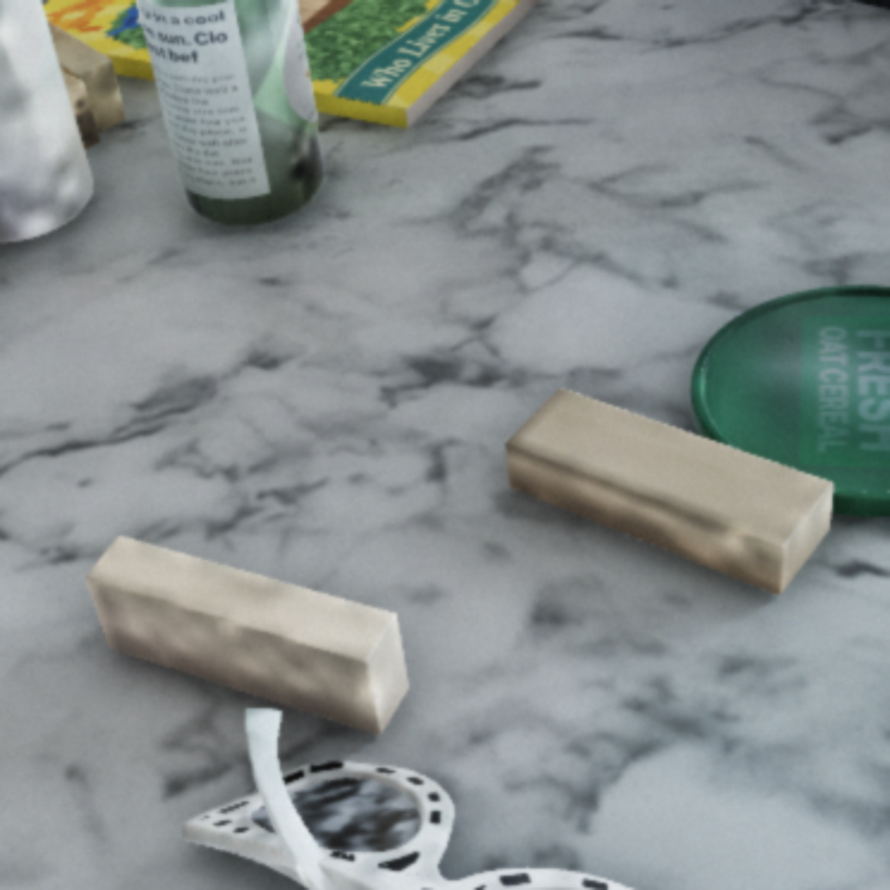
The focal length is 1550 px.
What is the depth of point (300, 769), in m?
0.340
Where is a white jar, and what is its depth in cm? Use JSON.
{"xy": [5, 49], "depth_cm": 48.5}
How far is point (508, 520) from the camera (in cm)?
38.9
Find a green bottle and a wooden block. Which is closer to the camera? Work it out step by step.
Green bottle: pixel (254, 108), depth ≈ 48.2 cm
Wooden block: pixel (594, 448), depth ≈ 38.0 cm
Comparison: 38.0 < 48.2
Answer: wooden block
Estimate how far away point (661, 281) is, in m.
0.451
